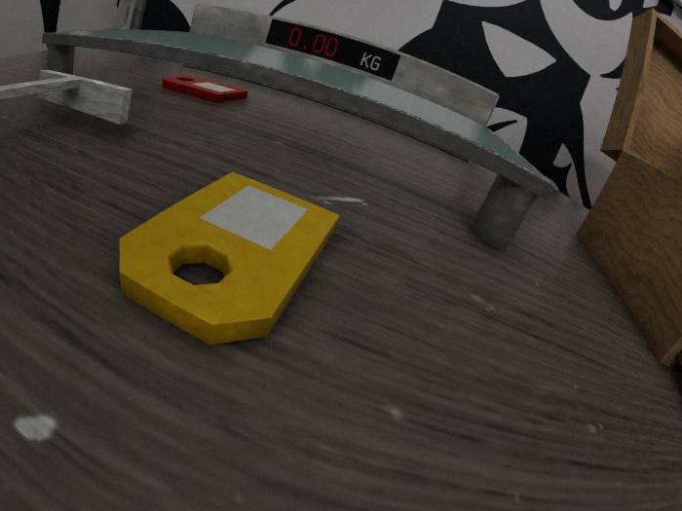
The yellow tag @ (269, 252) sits 7.7 cm from the camera.
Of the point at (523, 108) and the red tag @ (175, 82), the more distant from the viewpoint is the point at (523, 108).
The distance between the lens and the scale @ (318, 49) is 26.4 cm.
